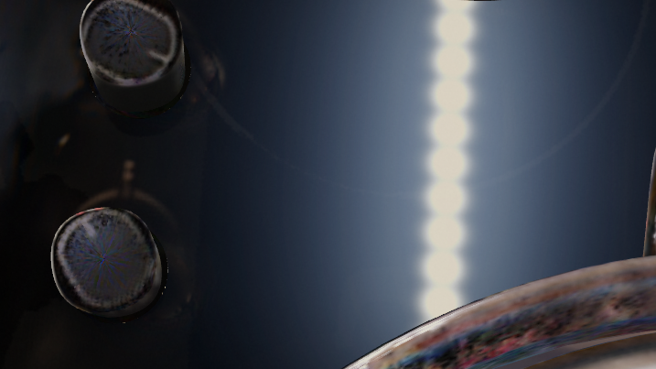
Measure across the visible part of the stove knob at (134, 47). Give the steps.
Real size: about 4.1 cm
Opposite edges: (85, 56), (182, 40)
Size in pixels = sqrt((182 - 85)^2 + (56 - 40)^2) = 98 px
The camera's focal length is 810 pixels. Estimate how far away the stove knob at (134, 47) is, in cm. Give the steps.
Depth = focal length * real size / size in pixels = 810 * 4.1 / 98 = 33.9 cm
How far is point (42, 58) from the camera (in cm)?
37.5
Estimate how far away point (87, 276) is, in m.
0.323
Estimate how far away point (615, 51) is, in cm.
37.7
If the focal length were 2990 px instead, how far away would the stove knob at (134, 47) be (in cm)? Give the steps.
Depth = focal length * real size / size in pixels = 2990 * 4.1 / 98 = 125.1 cm
